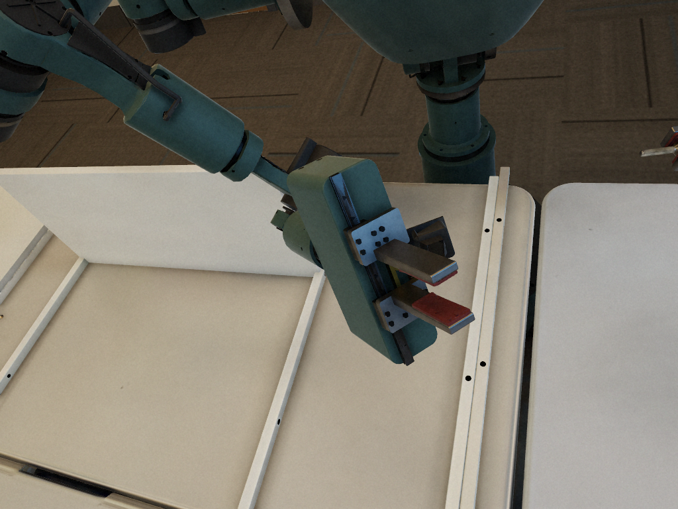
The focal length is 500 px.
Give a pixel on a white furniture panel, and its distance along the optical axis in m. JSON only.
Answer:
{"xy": [203, 211], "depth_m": 0.747}

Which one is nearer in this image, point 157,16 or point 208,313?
point 157,16

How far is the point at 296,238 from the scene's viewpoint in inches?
18.10

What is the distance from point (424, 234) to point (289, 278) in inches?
20.39

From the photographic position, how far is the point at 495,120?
2.033 meters

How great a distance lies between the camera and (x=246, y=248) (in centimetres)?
80.6

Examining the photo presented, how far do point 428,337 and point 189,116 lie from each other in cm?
27.1

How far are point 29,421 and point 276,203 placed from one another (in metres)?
0.541

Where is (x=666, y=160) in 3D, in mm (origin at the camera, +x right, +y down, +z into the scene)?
(1119, -323, 1706)

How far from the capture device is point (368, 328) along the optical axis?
38.3cm

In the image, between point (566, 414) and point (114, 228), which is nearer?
point (566, 414)

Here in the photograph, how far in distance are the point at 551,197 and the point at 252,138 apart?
0.548 meters

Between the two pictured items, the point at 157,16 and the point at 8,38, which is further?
the point at 157,16

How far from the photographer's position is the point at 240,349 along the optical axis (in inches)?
30.78

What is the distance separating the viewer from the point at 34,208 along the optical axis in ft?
2.828

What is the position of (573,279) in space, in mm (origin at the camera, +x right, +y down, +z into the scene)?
(337, 36, 716)

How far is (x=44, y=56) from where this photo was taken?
14.83 inches

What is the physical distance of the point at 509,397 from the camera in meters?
0.636

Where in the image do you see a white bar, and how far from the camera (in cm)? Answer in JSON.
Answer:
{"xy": [488, 315], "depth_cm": 69.5}
